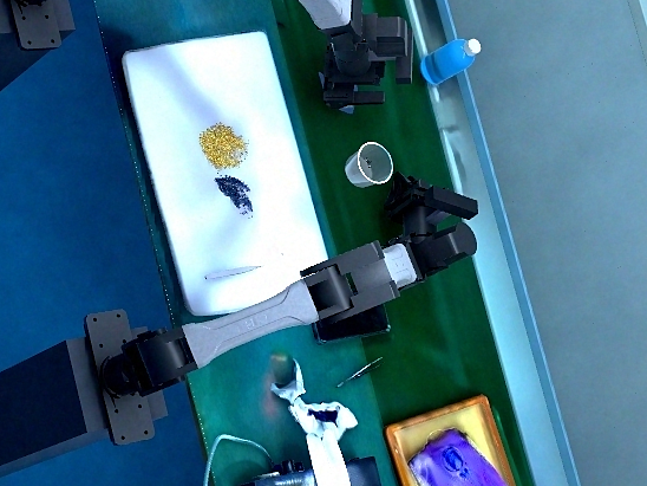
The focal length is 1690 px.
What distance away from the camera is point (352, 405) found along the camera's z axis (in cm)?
275.6

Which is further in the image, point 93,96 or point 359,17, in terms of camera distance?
point 93,96

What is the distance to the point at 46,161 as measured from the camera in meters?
3.42

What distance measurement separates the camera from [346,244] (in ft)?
9.30

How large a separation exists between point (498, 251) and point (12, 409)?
90.8 cm

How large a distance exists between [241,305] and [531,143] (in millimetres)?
624

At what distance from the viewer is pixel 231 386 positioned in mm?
2636

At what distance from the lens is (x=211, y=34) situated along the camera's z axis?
279.2cm

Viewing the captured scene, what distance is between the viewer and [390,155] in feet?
9.64

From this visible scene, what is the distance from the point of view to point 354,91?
281.0cm

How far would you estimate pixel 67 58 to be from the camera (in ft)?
11.52

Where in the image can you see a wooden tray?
[479, 415]

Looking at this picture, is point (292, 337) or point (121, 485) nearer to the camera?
point (292, 337)

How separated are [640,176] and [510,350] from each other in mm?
412

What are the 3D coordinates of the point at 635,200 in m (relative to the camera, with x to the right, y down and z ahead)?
(0.508, -0.069, 2.762)

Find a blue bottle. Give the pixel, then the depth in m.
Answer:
[449, 60], 2.953 m

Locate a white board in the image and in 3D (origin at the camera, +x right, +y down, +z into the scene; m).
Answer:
(241, 73), at (-0.135, -0.277, 2.779)

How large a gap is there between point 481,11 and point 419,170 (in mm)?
306

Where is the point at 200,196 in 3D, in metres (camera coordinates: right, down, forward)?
(-0.195, -0.073, 2.670)

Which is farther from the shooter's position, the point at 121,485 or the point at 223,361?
the point at 121,485

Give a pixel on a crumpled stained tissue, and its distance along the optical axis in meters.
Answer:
(309, 414), 2.695 meters

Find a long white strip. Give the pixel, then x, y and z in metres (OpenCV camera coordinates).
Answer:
(326, 479), at (0.005, 0.365, 2.620)
